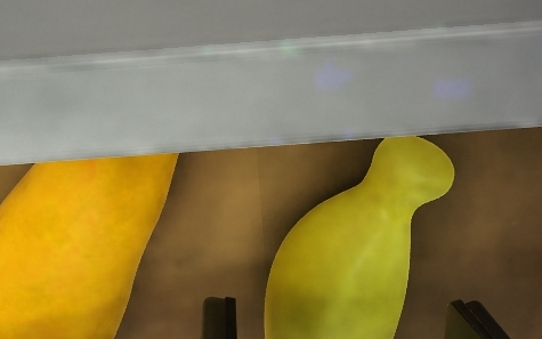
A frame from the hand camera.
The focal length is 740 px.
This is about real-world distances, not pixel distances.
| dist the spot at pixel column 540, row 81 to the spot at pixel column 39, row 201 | 9.1 centimeters |
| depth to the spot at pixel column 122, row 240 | 13.9 centimeters |
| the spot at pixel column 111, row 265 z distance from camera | 14.0 centimeters |
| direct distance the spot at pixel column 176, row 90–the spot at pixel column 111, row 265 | 7.2 centimeters |
